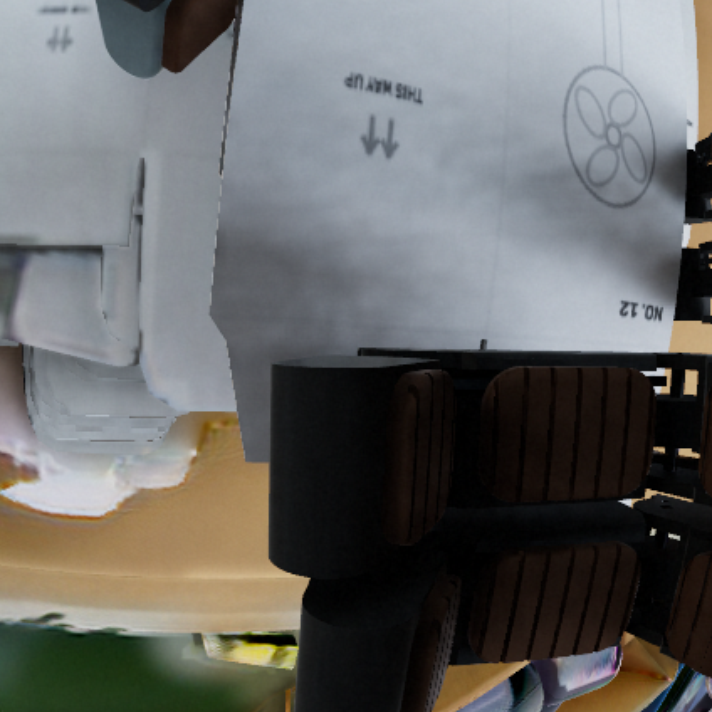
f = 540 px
The z-distance from the camera to the small yellow scrap @ (259, 647) is 11 inches.
From the viewpoint of this photo, the point at (497, 472) is 3 inches away.
In this image, the depth of the point at (47, 284) is roughly 5 inches.
A string stretched from the point at (269, 313) to the small yellow scrap @ (259, 647) would measure 10 inches.
The point at (91, 26) appears at a camera distance of 5 inches.
The direct distance between the point at (91, 26) and the point at (47, 284) works out to 3 inches.
The range from the camera to the point at (138, 96) is 5 inches.
Seen from the camera, of the point at (269, 313) and the point at (576, 390) the further one is the point at (269, 313).
